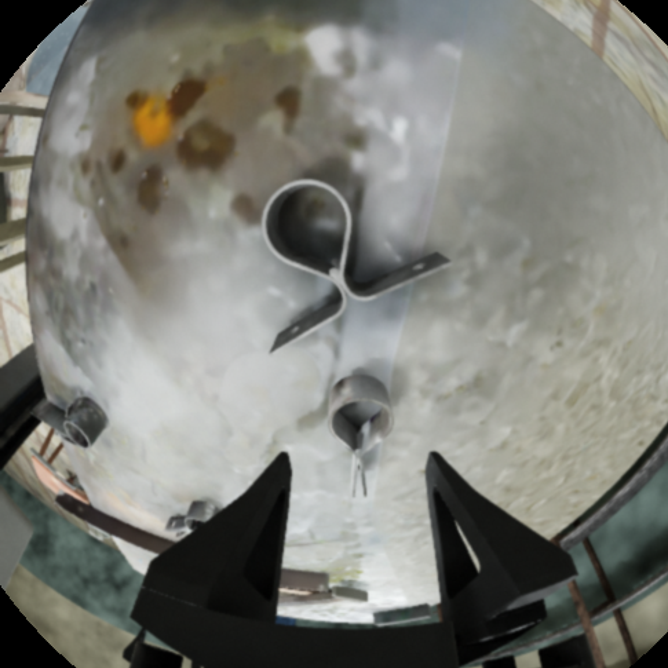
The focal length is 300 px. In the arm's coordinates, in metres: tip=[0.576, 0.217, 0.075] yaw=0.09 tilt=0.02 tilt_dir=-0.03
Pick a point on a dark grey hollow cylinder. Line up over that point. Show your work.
Dark grey hollow cylinder: at (92, 422)
Where the gripper would land: (354, 378)
Error right in the image: about -0.223 m
Error up in the image: about -0.042 m
Image right, in the arm's axes = (cos(yaw), sin(yaw)) = (cos(0.09), sin(0.09)) = (0.996, 0.090)
Image up, in the arm's axes = (-sin(yaw), cos(yaw)) = (-0.090, 0.996)
Move = error right * image right + error up * image up = -0.223 * (0.996, 0.090) + (-0.042) * (-0.090, 0.996) = (-0.218, -0.062) m
Target = tip + move = (0.576, 0.217) + (-0.218, -0.062) = (0.358, 0.155) m
Distance to move = sqrt((-0.218)^2 + (-0.062)^2) = 0.227 m
Lined up before moving (within 0.02 m)? 0.227 >= 0.02, so no
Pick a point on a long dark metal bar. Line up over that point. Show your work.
Long dark metal bar: at (150, 543)
Where the gripper would land: (354, 378)
Error right in the image: about -0.299 m
Error up in the image: about -0.298 m
Image right, in the arm's axes = (cos(yaw), sin(yaw)) = (cos(0.09), sin(0.09)) = (0.996, 0.090)
Image up, in the arm's axes = (-sin(yaw), cos(yaw)) = (-0.090, 0.996)
Move = error right * image right + error up * image up = -0.299 * (0.996, 0.090) + (-0.298) * (-0.090, 0.996) = (-0.271, -0.324) m
Target = tip + move = (0.576, 0.217) + (-0.271, -0.324) = (0.305, -0.107) m
Distance to move = sqrt((-0.271)^2 + (-0.324)^2) = 0.422 m
Lined up before moving (within 0.02 m)? 0.422 >= 0.02, so no
